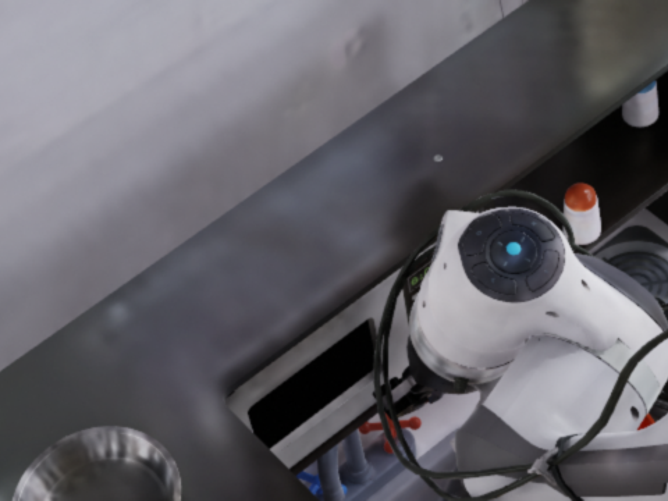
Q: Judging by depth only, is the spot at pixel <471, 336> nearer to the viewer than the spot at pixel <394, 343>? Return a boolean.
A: True
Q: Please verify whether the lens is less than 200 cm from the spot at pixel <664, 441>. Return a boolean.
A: True
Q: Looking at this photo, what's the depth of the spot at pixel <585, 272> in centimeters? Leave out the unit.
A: 114.7
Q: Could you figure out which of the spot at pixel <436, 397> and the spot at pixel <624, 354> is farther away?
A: spot at pixel <436, 397>
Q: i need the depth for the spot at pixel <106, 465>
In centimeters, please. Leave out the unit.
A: 129.6
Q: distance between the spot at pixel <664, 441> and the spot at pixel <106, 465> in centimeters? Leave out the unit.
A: 46.6
